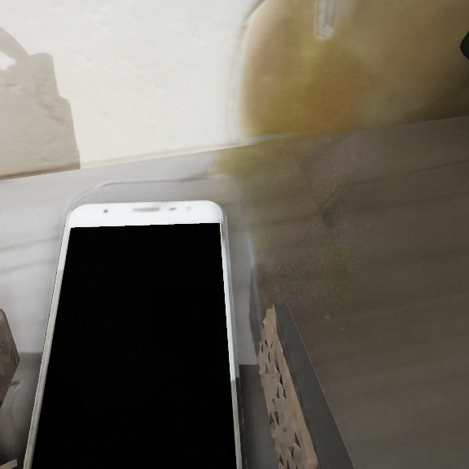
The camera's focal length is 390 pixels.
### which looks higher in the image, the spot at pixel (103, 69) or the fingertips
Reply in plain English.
The spot at pixel (103, 69) is higher in the image.

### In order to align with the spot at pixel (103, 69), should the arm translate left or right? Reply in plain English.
Relative to the end effector, the spot at pixel (103, 69) falls on the left.

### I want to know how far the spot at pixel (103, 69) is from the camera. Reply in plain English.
The spot at pixel (103, 69) lies at roughly 25.5 centimetres from the camera.

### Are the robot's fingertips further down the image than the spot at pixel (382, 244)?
Yes.

